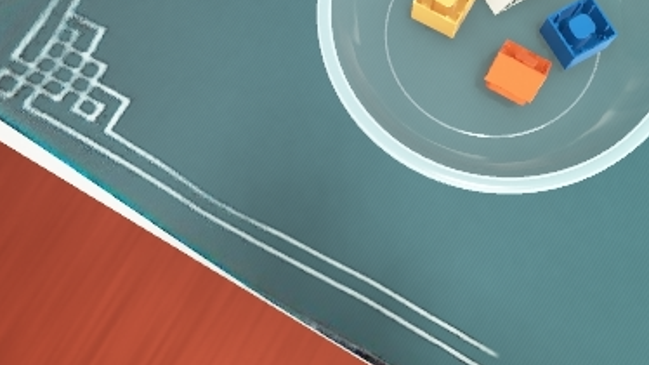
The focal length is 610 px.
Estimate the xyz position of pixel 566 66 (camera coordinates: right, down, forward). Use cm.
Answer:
(15.6, -7.4, 39.4)

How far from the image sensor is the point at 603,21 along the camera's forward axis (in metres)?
0.39

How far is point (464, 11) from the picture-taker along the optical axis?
391 millimetres

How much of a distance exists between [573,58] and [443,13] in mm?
87

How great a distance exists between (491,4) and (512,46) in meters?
0.04

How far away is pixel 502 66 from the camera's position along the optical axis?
373mm

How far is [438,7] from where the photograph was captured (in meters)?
0.40

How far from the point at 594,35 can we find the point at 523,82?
0.237 feet

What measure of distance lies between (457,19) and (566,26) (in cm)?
7.0

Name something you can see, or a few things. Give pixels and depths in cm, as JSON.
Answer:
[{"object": "orange building block", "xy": [524, 75], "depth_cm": 37.0}, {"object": "blue building block", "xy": [570, 46], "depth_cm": 38.2}]

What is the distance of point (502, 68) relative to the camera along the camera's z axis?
0.37 m

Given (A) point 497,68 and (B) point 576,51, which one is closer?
(A) point 497,68

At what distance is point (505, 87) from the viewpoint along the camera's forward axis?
0.38m

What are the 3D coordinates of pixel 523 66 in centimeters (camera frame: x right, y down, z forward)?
(11.9, -6.9, 36.8)

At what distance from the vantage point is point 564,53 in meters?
0.39

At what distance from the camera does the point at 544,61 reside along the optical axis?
39.1cm
